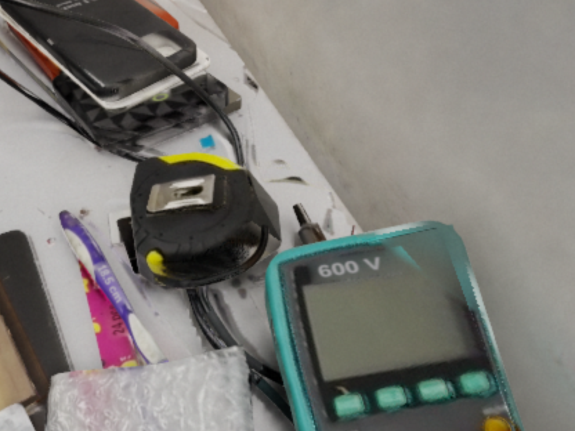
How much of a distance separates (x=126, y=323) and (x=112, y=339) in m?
0.013

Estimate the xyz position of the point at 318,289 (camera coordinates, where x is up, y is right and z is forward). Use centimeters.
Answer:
(-3.0, 1.2, 18.5)

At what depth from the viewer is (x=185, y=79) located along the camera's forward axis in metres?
0.295

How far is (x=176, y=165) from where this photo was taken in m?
0.245

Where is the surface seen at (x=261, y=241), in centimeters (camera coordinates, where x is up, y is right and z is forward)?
(-1.3, -1.3, 22.7)

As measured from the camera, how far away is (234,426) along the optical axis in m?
0.182

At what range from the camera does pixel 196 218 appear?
22.5 cm

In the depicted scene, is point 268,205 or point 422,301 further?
point 268,205

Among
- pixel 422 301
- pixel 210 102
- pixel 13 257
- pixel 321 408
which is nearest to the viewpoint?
pixel 321 408

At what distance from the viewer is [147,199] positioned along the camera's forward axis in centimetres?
23.3

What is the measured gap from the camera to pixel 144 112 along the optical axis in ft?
0.977

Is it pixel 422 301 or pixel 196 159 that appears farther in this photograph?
pixel 196 159

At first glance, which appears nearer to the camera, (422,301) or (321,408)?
(321,408)

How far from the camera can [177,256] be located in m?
0.214

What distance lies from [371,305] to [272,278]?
40 millimetres

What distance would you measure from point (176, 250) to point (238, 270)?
0.101 ft

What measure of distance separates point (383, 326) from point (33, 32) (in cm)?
30.5

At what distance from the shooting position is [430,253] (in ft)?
0.647

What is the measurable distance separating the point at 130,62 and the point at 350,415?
25.4 cm

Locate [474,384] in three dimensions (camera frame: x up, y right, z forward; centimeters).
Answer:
(-6.2, 6.8, 17.0)

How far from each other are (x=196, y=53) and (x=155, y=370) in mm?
226

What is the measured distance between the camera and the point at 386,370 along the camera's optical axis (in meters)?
0.171

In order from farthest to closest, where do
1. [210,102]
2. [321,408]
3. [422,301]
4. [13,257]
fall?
[210,102], [13,257], [422,301], [321,408]
